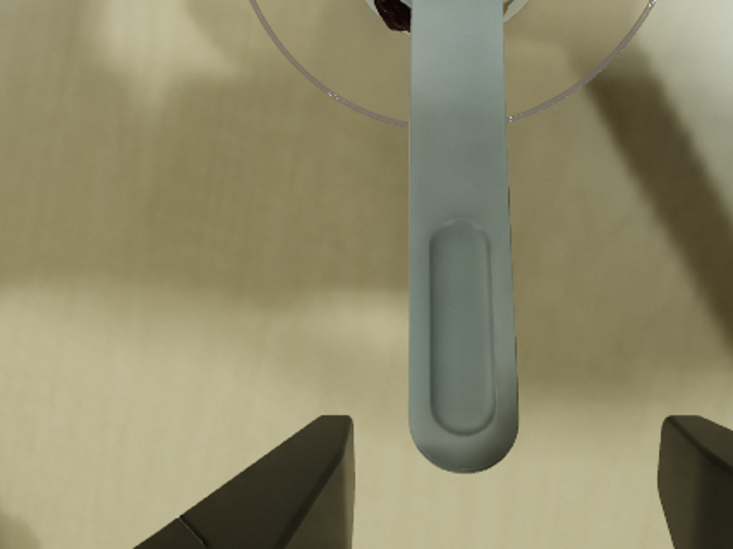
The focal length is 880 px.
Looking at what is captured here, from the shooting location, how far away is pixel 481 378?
0.152 meters

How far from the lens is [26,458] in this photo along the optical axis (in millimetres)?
289

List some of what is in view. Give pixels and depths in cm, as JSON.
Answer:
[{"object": "grey spoon", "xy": [466, 383], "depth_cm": 15.2}]

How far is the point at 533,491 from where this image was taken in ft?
0.912

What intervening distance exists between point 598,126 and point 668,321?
0.203 feet

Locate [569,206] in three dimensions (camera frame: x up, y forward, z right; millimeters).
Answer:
(19, 252, 58)

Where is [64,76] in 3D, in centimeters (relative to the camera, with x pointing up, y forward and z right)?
(5.8, 25.3, -8.8)

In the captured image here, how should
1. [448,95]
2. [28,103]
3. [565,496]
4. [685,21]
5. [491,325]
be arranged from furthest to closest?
[565,496] > [28,103] > [685,21] > [448,95] > [491,325]

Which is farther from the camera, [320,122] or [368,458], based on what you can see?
[368,458]

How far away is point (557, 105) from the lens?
245 mm

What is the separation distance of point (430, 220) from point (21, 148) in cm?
15.1

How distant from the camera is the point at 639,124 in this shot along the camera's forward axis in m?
0.245

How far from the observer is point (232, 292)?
268mm

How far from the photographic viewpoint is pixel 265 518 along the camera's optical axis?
0.245ft

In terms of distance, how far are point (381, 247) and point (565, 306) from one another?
57 millimetres

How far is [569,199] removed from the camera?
252 mm

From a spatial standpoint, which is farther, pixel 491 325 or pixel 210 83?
pixel 210 83

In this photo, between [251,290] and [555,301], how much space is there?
0.091 m
